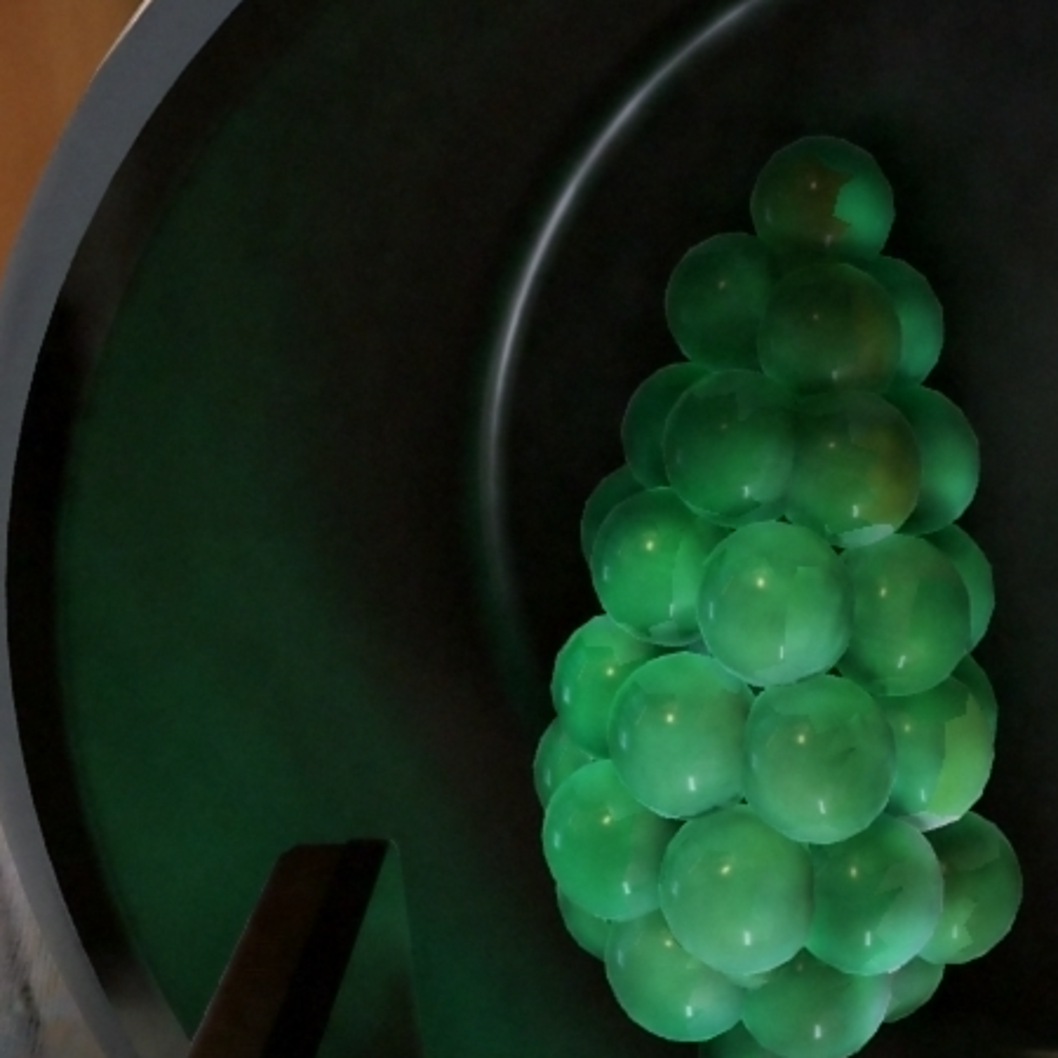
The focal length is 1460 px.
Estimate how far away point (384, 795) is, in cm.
13.6
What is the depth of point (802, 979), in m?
0.119
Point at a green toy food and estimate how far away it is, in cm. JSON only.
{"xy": [807, 680], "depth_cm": 11.3}
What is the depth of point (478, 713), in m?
0.152
